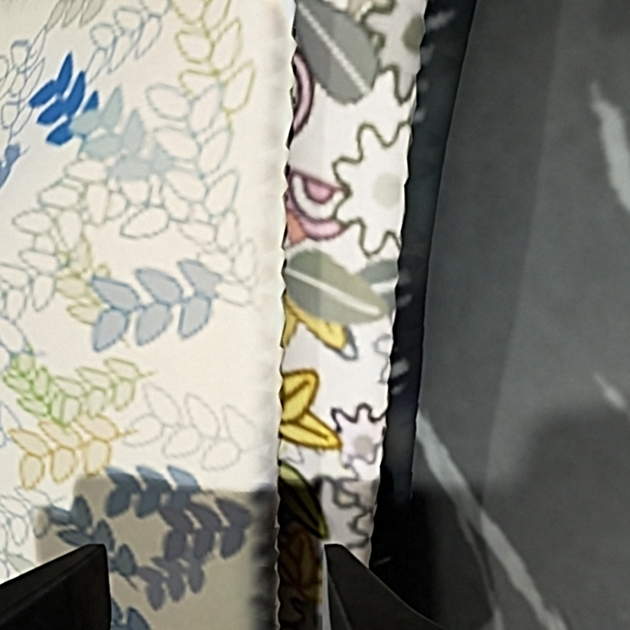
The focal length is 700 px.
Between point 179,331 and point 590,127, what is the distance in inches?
4.14

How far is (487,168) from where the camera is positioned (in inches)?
7.26

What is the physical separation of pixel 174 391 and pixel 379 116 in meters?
0.075

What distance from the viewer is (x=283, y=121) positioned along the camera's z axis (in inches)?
5.49

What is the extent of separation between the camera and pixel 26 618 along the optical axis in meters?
0.076

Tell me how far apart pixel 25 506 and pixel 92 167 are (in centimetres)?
9.1

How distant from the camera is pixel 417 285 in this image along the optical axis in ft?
0.577

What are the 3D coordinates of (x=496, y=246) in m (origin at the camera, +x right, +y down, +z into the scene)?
(0.048, -0.018, 0.187)

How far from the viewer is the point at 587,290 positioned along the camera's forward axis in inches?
6.82

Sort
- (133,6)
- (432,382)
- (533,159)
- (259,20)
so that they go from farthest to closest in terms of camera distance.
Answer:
(432,382)
(533,159)
(133,6)
(259,20)

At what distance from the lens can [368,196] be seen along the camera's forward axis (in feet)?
0.471

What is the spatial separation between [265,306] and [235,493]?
0.045m

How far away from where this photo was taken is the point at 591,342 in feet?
0.574

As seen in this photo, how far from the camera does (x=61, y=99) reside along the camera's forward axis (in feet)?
0.546

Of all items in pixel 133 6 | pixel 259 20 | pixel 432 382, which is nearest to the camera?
pixel 259 20

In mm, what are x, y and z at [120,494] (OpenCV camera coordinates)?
(-48, 44, 172)

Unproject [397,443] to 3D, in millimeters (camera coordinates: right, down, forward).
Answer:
(22, 34, 188)

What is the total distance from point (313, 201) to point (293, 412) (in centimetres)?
5.1

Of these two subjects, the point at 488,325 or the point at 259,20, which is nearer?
the point at 259,20

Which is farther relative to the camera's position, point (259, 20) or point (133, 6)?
point (133, 6)

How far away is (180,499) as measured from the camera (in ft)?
0.546

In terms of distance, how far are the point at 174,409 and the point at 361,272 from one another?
0.054m

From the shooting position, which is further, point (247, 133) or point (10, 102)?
point (10, 102)
